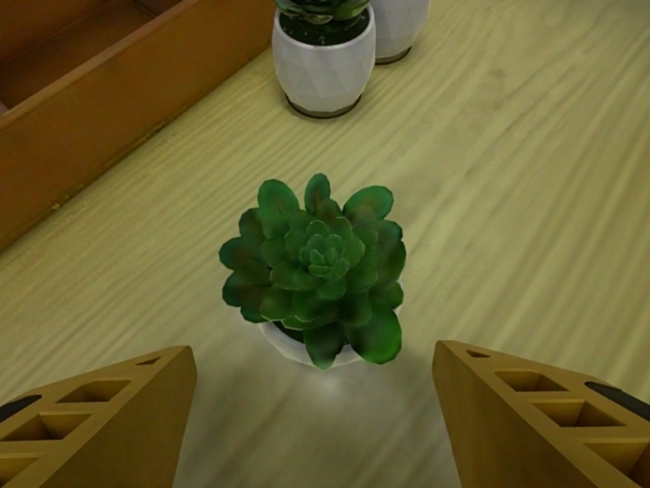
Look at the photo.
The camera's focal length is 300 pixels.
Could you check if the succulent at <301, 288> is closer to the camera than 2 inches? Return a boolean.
False
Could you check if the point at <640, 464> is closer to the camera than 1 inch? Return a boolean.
False
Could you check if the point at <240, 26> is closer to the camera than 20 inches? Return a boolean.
True
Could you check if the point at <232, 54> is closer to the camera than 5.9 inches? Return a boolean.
False
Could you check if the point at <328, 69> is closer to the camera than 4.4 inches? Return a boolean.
False
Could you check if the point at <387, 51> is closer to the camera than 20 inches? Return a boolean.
True
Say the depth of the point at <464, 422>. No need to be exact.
It's roughly 3 inches from the lens.
